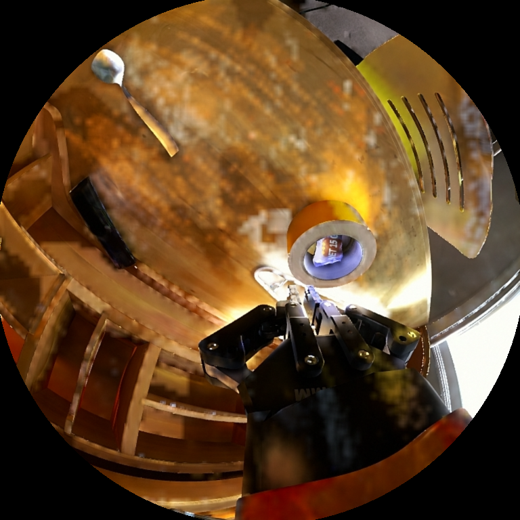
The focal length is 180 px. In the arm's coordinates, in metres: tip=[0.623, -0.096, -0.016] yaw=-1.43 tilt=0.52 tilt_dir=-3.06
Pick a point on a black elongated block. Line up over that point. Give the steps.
Black elongated block: pixel (105, 236)
Where the gripper would land: (295, 251)
Error right in the picture ≈ -0.324 m
Error up in the picture ≈ -0.001 m
Picture right, in the arm's axes = (cos(yaw), sin(yaw)) = (cos(-1.43), sin(-1.43)) = (0.140, -0.990)
Picture up, in the arm's axes = (-sin(yaw), cos(yaw)) = (0.990, 0.140)
Move = error right × picture right + error up × picture up = -0.324 × (0.140, -0.990) + (-0.001) × (0.990, 0.140) = (-0.046, 0.321) m
Goal = tip + move = (0.623, -0.096) + (-0.046, 0.321) = (0.577, 0.225) m
Length of the move = √((-0.046)² + 0.321²) = 0.324 m
Lined up before moving (within 0.02 m)? 0.324 ≥ 0.02, so no
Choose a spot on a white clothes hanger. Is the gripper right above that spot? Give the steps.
White clothes hanger: pixel (290, 278)
Where the gripper would land: (295, 251)
Error right in the picture ≈ 0.006 m (as if seen from straight overhead; perspective puts the point's pixel left of the landing spot)
Error up in the picture ≈ -0.098 m
Picture right, in the arm's axes = (cos(yaw), sin(yaw)) = (cos(-1.43), sin(-1.43)) = (0.140, -0.990)
Picture up, in the arm's axes = (-sin(yaw), cos(yaw)) = (0.990, 0.140)
Move = error right × picture right + error up × picture up = 0.006 × (0.140, -0.990) + (-0.098) × (0.990, 0.140) = (-0.096, -0.020) m
Goal = tip + move = (0.623, -0.096) + (-0.096, -0.020) = (0.527, -0.116) m
Length of the move = √((-0.096)² + (-0.020)²) = 0.098 m
Lined up (within 0.02 m)? 0.098 ≥ 0.02, so no
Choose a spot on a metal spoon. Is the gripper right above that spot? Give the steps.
Metal spoon: pixel (155, 128)
Where the gripper would land: (295, 251)
Error right in the picture ≈ -0.168 m
Error up in the picture ≈ 0.146 m
Picture right, in the arm's axes = (cos(yaw), sin(yaw)) = (cos(-1.43), sin(-1.43)) = (0.140, -0.990)
Picture up, in the arm's axes = (-sin(yaw), cos(yaw)) = (0.990, 0.140)
Move = error right × picture right + error up × picture up = -0.168 × (0.140, -0.990) + 0.146 × (0.990, 0.140) = (0.121, 0.187) m
Goal = tip + move = (0.623, -0.096) + (0.121, 0.187) = (0.744, 0.091) m
Length of the move = √(0.121² + 0.187²) = 0.223 m
Lined up (within 0.02 m)? 0.223 ≥ 0.02, so no
